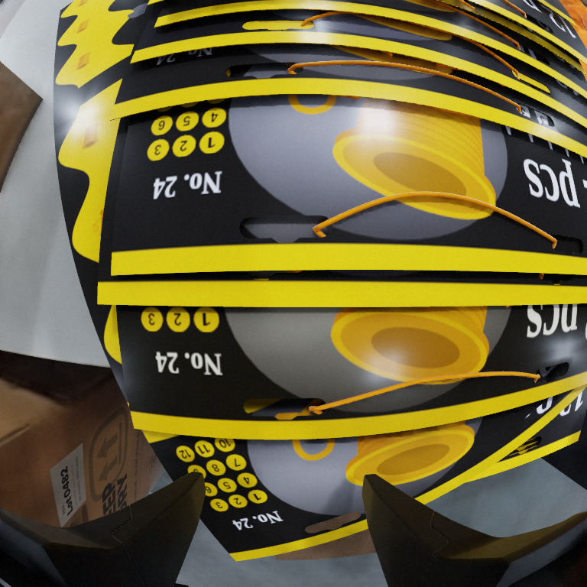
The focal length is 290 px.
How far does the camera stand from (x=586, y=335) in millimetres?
89

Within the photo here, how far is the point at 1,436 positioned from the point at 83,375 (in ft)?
0.614

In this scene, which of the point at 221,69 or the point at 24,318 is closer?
the point at 221,69

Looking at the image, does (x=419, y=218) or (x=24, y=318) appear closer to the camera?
(x=419, y=218)

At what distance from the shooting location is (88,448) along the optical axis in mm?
305

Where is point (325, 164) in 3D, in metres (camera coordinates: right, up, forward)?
(0.010, 0.039, 0.083)

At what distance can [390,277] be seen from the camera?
85mm

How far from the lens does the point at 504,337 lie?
89 millimetres

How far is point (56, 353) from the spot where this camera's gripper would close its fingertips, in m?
0.162

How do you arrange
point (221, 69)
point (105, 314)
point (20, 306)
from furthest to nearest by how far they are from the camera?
point (20, 306)
point (105, 314)
point (221, 69)

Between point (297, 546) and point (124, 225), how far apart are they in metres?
0.157

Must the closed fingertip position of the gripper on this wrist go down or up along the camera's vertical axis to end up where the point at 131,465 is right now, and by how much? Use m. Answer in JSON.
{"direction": "down", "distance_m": 0.294}

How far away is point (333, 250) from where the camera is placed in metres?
0.082

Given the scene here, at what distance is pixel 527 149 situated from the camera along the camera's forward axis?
0.083 m

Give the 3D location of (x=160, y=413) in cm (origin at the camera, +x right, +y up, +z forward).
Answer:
(-4.7, -4.2, 9.0)

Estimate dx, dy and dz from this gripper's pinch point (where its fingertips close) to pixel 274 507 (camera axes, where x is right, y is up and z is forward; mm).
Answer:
(-4, -21, 13)

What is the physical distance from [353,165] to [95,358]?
0.168 metres

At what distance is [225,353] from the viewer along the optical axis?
0.291 feet

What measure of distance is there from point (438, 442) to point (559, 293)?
81mm

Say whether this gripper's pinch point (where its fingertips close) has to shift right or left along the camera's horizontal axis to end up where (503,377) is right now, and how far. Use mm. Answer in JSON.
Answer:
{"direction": "right", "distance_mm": 85}

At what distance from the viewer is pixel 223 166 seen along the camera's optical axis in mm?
83

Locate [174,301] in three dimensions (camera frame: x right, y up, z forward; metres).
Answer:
(-0.036, -0.002, 0.085)

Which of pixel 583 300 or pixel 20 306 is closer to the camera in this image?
pixel 583 300

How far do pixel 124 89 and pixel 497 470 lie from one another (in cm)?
23.8

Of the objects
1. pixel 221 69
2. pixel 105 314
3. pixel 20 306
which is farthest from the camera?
pixel 20 306

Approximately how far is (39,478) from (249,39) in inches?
16.30

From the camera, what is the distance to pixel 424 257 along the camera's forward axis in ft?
0.270
